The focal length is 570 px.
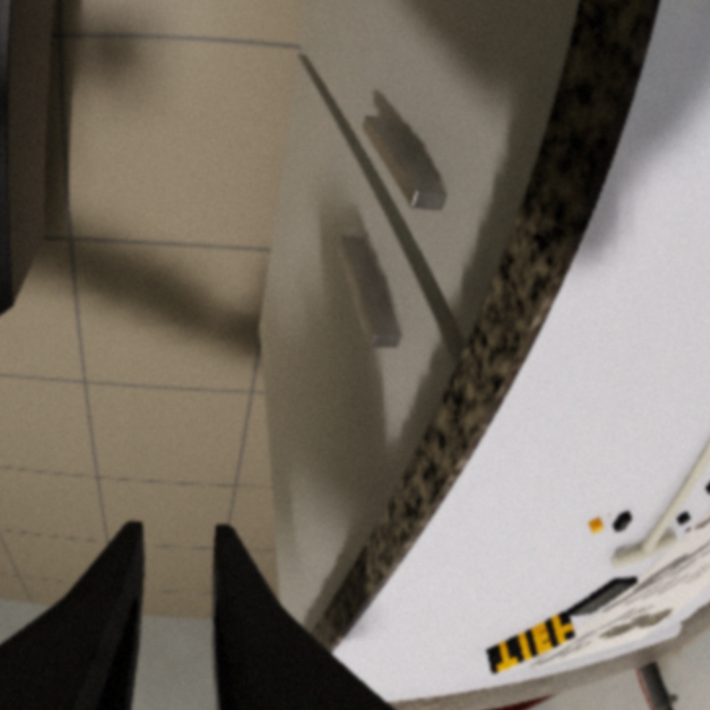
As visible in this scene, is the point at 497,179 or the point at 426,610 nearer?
the point at 497,179

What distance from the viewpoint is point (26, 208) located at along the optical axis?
75.5cm

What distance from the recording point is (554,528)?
0.940 feet

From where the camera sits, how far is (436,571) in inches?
11.54

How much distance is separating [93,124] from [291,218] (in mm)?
403

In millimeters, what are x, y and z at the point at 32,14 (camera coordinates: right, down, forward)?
(-404, -449, 566)

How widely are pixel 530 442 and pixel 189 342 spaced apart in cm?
107.8

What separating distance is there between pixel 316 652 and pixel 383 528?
0.239m

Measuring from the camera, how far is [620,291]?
17.6 cm

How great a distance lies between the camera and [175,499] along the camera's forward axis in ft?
5.296

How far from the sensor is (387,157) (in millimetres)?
337

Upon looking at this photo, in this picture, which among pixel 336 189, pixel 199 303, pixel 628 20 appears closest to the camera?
pixel 628 20

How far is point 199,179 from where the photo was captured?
0.956m

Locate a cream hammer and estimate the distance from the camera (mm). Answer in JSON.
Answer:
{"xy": [636, 552], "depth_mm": 328}

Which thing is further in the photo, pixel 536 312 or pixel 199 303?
pixel 199 303

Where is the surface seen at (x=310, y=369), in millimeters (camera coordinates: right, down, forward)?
(-48, 16, 627)

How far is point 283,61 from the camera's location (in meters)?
0.844

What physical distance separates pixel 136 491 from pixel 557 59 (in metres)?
1.625
